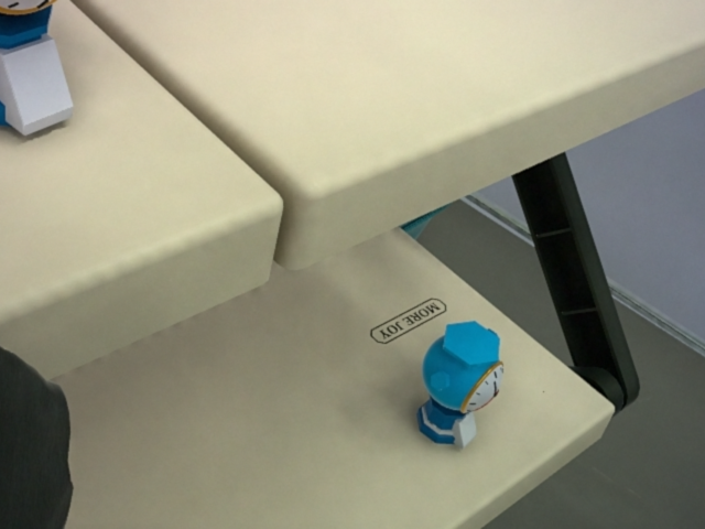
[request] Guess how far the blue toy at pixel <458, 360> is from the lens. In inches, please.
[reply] It's about 14.2 in away.
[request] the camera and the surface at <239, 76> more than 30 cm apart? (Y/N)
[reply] N
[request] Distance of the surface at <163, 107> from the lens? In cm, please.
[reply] 17.0 cm from the camera.
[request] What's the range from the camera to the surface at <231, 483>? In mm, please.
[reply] Roughly 357 mm from the viewpoint.
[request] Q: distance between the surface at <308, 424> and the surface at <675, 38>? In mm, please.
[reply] Estimated: 211 mm.
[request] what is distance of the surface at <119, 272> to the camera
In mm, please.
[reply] Approximately 141 mm.
